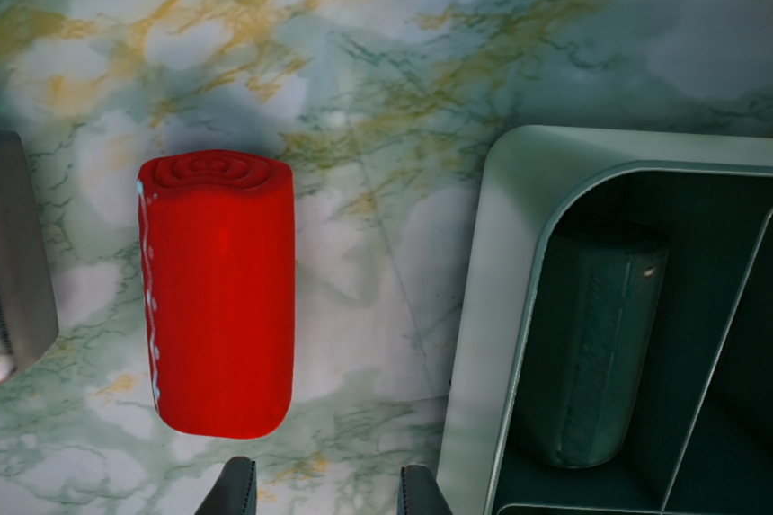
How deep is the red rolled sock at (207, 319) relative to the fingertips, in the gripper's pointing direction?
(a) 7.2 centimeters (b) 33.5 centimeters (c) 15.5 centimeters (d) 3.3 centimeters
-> (a) 7.2 centimeters
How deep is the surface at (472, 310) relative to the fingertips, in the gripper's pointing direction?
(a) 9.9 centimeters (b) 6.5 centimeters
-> (a) 9.9 centimeters
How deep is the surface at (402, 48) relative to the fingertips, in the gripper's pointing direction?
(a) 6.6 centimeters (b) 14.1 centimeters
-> (b) 14.1 centimeters
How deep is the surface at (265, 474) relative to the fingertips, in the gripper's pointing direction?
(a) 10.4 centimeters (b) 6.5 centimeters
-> (a) 10.4 centimeters
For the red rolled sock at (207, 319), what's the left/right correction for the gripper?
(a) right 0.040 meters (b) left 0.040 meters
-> (b) left 0.040 meters
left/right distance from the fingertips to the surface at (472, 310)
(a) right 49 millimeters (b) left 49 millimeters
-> (a) right 49 millimeters
